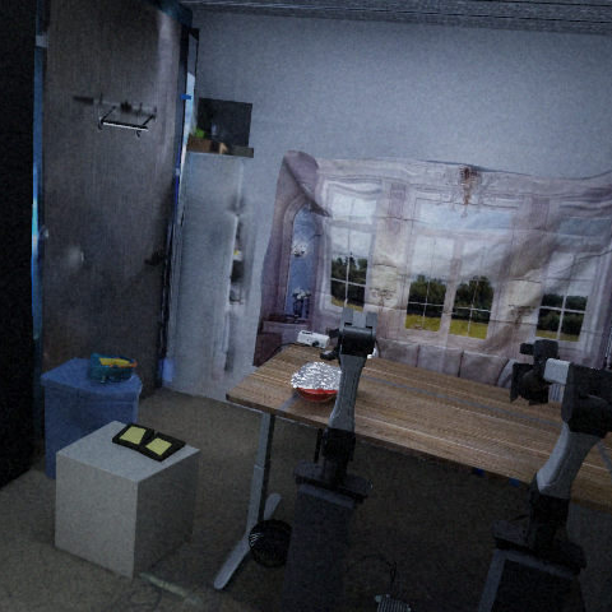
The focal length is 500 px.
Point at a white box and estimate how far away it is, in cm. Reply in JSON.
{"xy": [138, 491], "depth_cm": 182.1}
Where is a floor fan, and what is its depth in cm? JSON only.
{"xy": [274, 542], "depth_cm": 210.1}
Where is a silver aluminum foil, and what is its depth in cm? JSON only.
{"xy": [315, 378], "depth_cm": 170.4}
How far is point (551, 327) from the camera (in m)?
2.049
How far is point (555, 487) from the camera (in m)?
1.092
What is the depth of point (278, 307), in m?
2.341
